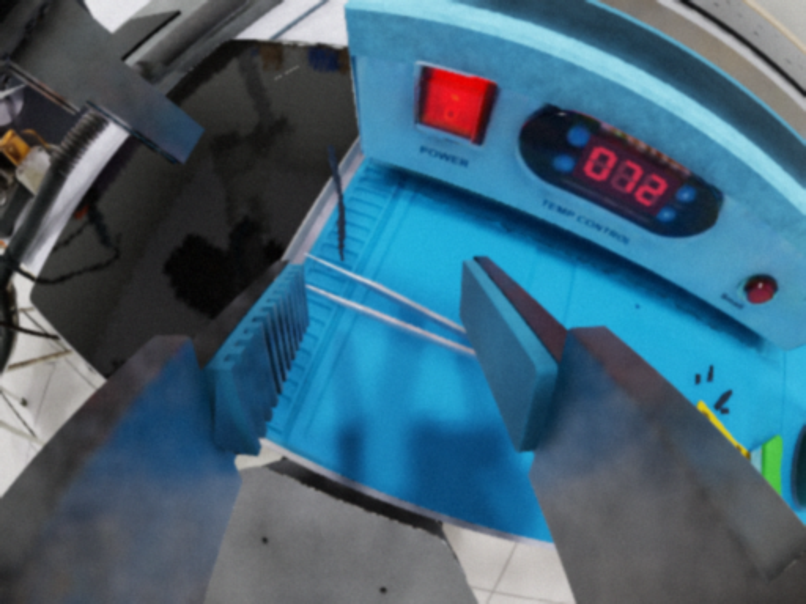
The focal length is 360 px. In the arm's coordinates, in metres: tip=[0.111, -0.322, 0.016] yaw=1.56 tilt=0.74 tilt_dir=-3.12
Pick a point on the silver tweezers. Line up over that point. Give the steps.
Silver tweezers: at (408, 327)
Spot straight below the gripper: (388, 337)
Offset right in the image ≈ 0.007 m
Offset up in the image ≈ 0.001 m
Image right, in the arm's axes = (cos(yaw), sin(yaw)) = (cos(1.56), sin(1.56)) = (0.011, 1.000)
Image up, in the arm's axes = (-sin(yaw), cos(yaw)) = (-1.000, 0.011)
Move = offset right × image right + offset up × image up = 0.007 × (0.011, 1.000) + 0.001 × (-1.000, 0.011) = (-0.001, 0.007) m
Target = tip + move = (0.111, -0.322) + (-0.001, 0.007) = (0.110, -0.315) m
Length of the move = √((-0.001)² + 0.007²) = 0.007 m
Lined up before the move (within 0.02 m)? 0.007 < 0.02, so yes
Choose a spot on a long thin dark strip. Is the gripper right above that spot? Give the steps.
Long thin dark strip: at (336, 173)
Spot straight below the gripper: (388, 337)
Offset right in the image ≈ -0.023 m
Offset up in the image ≈ 0.074 m
Image right, in the arm's axes = (cos(yaw), sin(yaw)) = (cos(1.56), sin(1.56)) = (0.011, 1.000)
Image up, in the arm's axes = (-sin(yaw), cos(yaw)) = (-1.000, 0.011)
Move = offset right × image right + offset up × image up = -0.023 × (0.011, 1.000) + 0.074 × (-1.000, 0.011) = (-0.074, -0.022) m
Target = tip + move = (0.111, -0.322) + (-0.074, -0.022) = (0.037, -0.344) m
Length of the move = √((-0.074)² + (-0.022)²) = 0.077 m
Lined up (within 0.02 m)? 0.077 ≥ 0.02, so no
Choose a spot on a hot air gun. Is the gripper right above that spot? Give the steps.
Hot air gun: at (180, 36)
Spot straight below the gripper: (388, 337)
Offset right in the image ≈ -0.153 m
Offset up in the image ≈ 0.216 m
Image right, in the arm's axes = (cos(yaw), sin(yaw)) = (cos(1.56), sin(1.56)) = (0.011, 1.000)
Image up, in the arm's axes = (-sin(yaw), cos(yaw)) = (-1.000, 0.011)
Move = offset right × image right + offset up × image up = -0.153 × (0.011, 1.000) + 0.216 × (-1.000, 0.011) = (-0.218, -0.151) m
Target = tip + move = (0.111, -0.322) + (-0.218, -0.151) = (-0.107, -0.473) m
Length of the move = √((-0.218)² + (-0.151)²) = 0.265 m
Lined up (within 0.02 m)? 0.265 ≥ 0.02, so no
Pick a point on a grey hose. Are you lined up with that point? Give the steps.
Grey hose: at (35, 209)
Spot straight below the gripper: (388, 337)
Offset right in the image ≈ -0.236 m
Offset up in the image ≈ 0.079 m
Image right, in the arm's axes = (cos(yaw), sin(yaw)) = (cos(1.56), sin(1.56)) = (0.011, 1.000)
Image up, in the arm's axes = (-sin(yaw), cos(yaw)) = (-1.000, 0.011)
Move = offset right × image right + offset up × image up = -0.236 × (0.011, 1.000) + 0.079 × (-1.000, 0.011) = (-0.082, -0.235) m
Target = tip + move = (0.111, -0.322) + (-0.082, -0.235) = (0.029, -0.557) m
Length of the move = √((-0.082)² + (-0.235)²) = 0.249 m
Lined up (within 0.02 m)? 0.249 ≥ 0.02, so no
